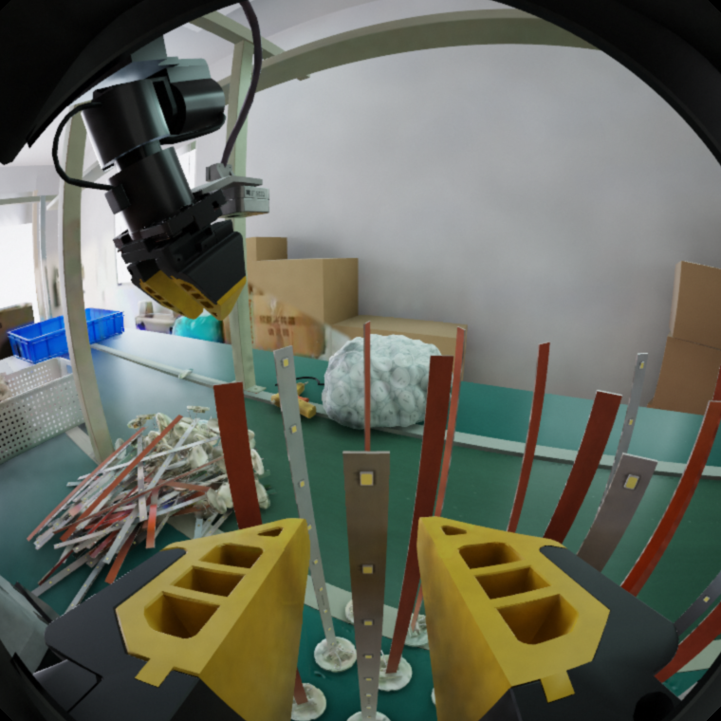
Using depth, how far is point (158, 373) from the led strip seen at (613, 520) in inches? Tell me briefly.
About 47.6 inches.
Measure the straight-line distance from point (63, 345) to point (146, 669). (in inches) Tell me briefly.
My estimate is 72.8 inches.
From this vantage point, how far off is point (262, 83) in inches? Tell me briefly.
The camera is 31.6 inches from point (262, 83).
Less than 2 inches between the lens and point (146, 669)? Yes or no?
yes
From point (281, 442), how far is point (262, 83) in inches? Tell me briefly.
It comes to 41.3 inches.
